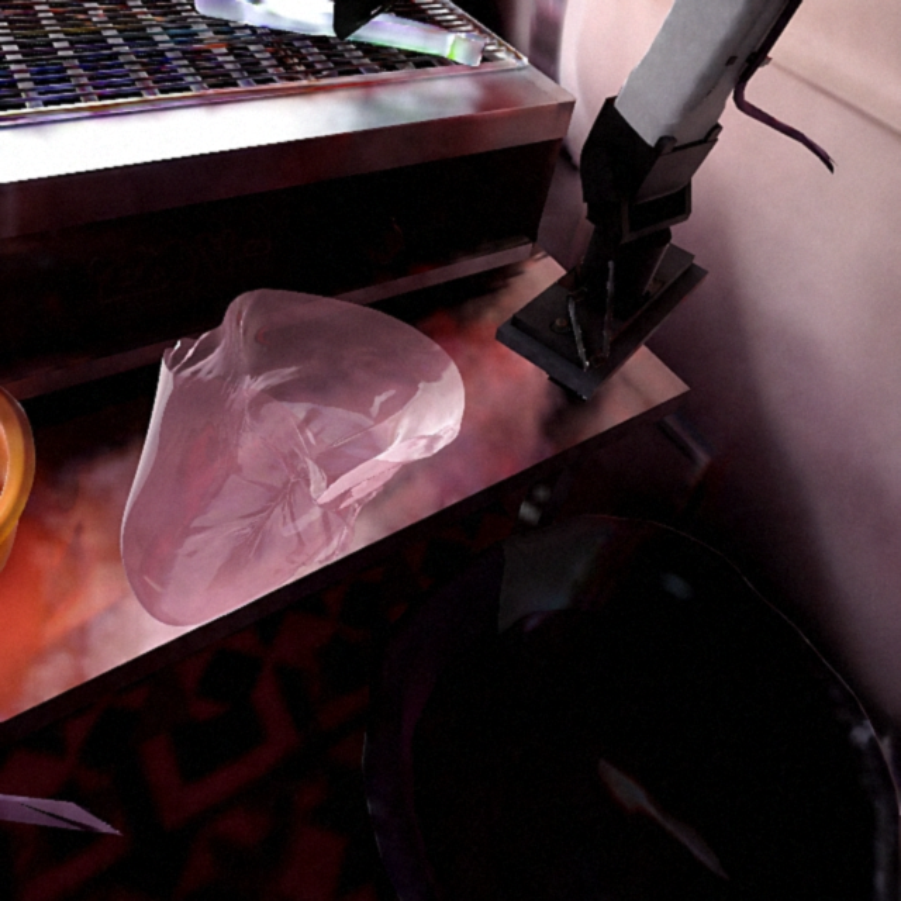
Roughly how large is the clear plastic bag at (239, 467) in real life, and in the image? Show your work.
Actual size ≈ 28.3 cm
Opposite edges: (129, 583), (385, 314)
Size in the image = sqrt((385 - 129)^2 + (583 - 314)^2) = 371 px
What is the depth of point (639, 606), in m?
0.905
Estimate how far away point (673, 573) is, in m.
0.847
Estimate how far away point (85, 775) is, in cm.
102.7
